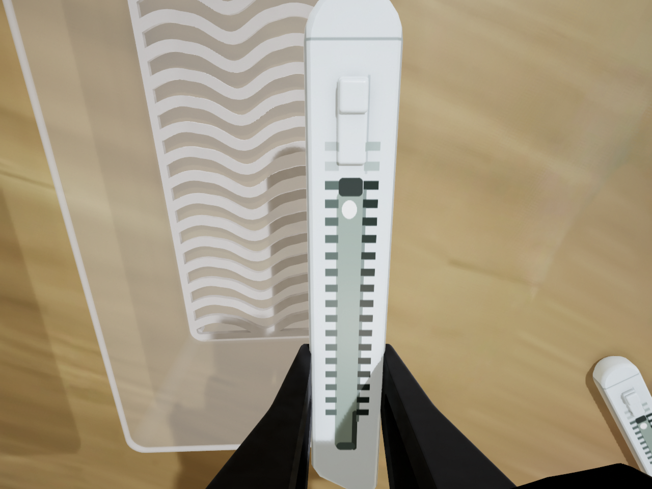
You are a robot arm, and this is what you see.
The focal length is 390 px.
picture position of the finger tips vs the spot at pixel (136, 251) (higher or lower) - lower
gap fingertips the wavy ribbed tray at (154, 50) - 14.9 cm
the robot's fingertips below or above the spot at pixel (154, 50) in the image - below
